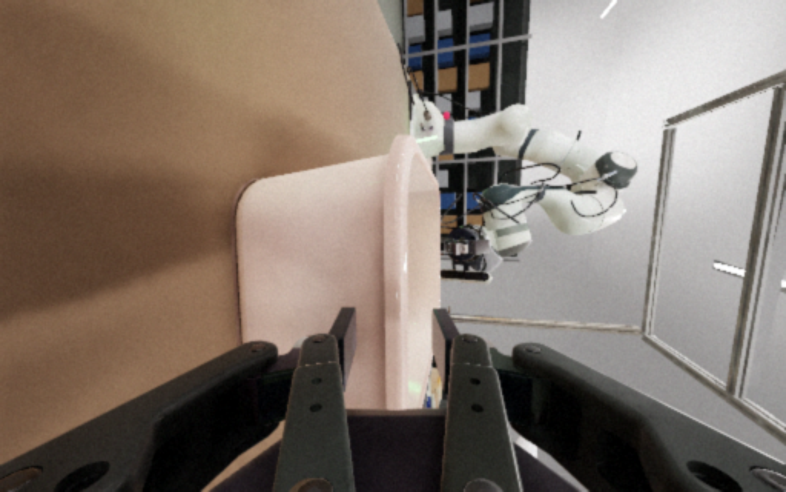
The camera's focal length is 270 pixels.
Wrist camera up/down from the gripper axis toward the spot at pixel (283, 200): up
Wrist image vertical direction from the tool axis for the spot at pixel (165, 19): up
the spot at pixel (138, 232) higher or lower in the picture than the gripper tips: higher
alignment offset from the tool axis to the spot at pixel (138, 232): left by 14.3 cm / up by 4.7 cm
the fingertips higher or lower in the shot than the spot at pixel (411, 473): higher
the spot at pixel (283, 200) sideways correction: left by 8.1 cm
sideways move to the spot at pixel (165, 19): left by 13.9 cm
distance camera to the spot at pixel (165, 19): 16.3 cm
